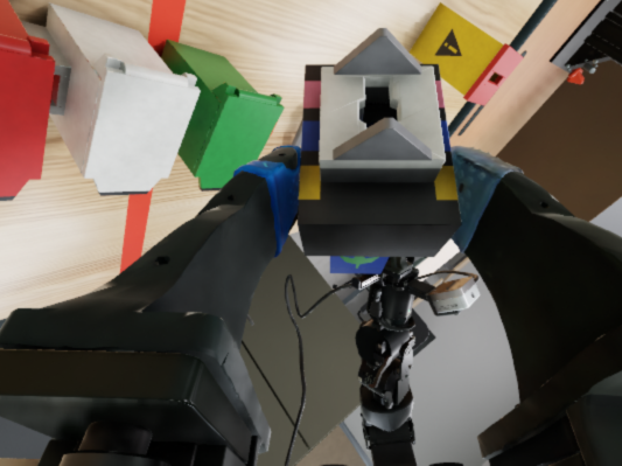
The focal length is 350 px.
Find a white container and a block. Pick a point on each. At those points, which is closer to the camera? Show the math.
White container: pixel (113, 111), depth ~ 16.8 cm
Block: pixel (396, 172), depth ~ 9.4 cm
Depths: 9.4 < 16.8
Answer: block
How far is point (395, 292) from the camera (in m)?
0.420
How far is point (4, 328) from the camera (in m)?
0.045
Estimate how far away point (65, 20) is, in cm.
18.0
